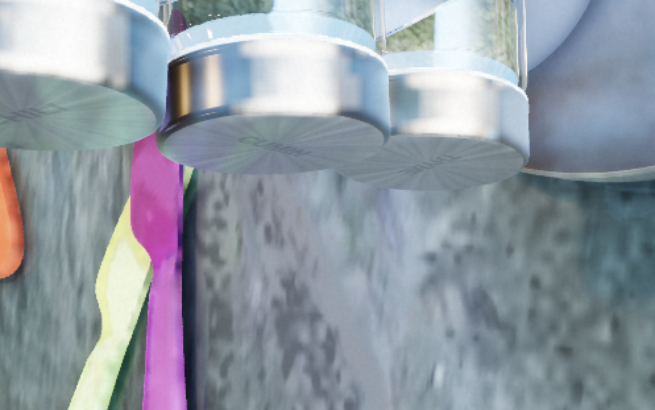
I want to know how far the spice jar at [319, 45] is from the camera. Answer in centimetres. 24.4 centimetres or so.
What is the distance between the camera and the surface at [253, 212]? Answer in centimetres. About 42.6 centimetres.
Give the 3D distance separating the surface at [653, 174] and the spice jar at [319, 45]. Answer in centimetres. It's about 11.5 centimetres.
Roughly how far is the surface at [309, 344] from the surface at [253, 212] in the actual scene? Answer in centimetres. roughly 4.5 centimetres
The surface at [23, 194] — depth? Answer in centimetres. Roughly 49.1 centimetres from the viewpoint.
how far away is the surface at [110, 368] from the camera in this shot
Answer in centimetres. I'd estimate 45.1 centimetres.
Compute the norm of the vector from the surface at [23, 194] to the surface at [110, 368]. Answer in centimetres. It's about 7.8 centimetres.
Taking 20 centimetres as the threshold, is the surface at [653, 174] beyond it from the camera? Yes
